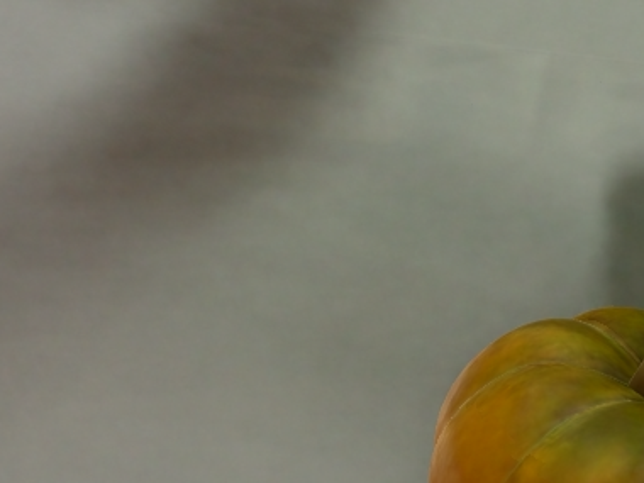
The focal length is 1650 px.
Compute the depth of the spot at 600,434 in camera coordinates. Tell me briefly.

25.3 cm or so.

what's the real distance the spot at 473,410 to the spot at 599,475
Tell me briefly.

Best guess: 2.9 cm.

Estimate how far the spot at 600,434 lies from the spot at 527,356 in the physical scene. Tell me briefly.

Approximately 2.6 cm.

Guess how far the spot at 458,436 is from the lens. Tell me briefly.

Estimated at 27.0 cm.

